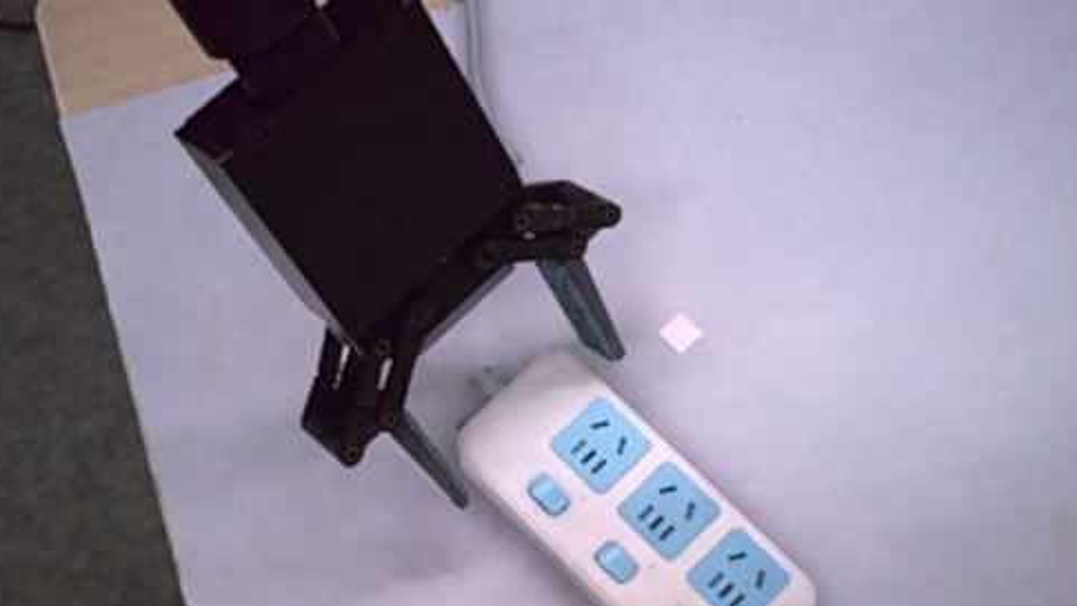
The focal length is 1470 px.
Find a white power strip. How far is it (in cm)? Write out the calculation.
Pixel: (720, 564)
Opposite edges: (570, 580), (688, 462)
Size in the image = √((688 − 570)² + (580 − 462)²) = 167 px
Actual size ≈ 7.3 cm
Depth = focal length × actual size ÷ size in the image = 1470 × 7.3 ÷ 167 = 64.3 cm
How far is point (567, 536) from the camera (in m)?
0.640
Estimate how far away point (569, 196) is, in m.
0.619
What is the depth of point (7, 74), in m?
1.494
